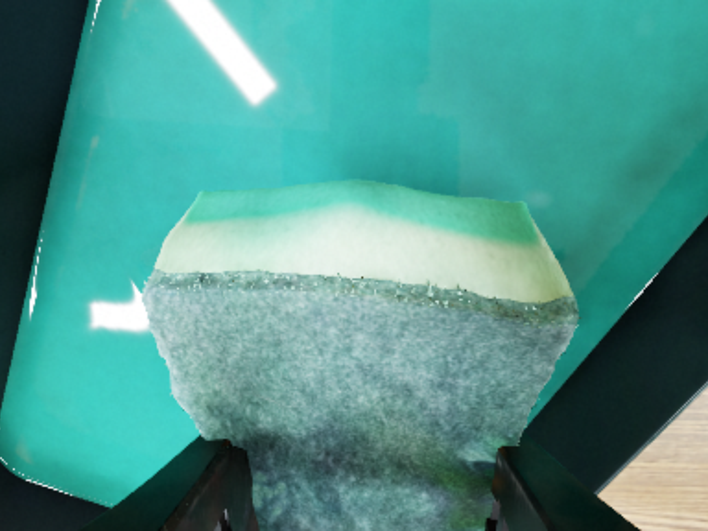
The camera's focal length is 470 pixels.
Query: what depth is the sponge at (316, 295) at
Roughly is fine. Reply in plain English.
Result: Looks like 6 centimeters.
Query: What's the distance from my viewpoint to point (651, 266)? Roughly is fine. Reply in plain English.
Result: 14 centimeters from the camera.
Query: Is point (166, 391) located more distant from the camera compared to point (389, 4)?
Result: yes
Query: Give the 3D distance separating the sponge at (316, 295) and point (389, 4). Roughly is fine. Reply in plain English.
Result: I get 9 centimeters.
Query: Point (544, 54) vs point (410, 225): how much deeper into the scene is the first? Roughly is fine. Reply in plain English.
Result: It's 5 centimeters farther away.
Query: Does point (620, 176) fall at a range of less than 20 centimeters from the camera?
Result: yes
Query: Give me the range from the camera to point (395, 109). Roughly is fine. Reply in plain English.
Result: The depth is 12 centimeters.
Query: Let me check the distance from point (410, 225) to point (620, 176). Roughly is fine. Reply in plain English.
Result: Around 9 centimeters.
